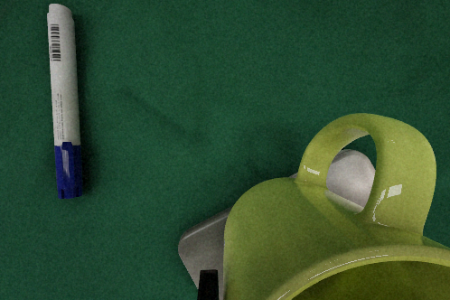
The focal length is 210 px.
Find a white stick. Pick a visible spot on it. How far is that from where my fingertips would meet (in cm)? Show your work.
Where the fingertips would meet: at (228, 288), depth ~ 9.0 cm
White stick: at (65, 38), depth ~ 14.2 cm
Ahead = object depth - fingertip depth = 14.2 - 9.0 = 5.2 cm
Right of the fingertips ~ -10.7 cm
Down from the fingertips ~ -13.4 cm
Total distance = sqrt(ahead**2 + right**2 + down**2) = sqrt(5.2**2 + (-10.7)**2 + (-13.4)**2) = 17.9 cm
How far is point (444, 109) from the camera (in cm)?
14.8
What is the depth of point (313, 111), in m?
0.15
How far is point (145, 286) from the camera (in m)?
0.16
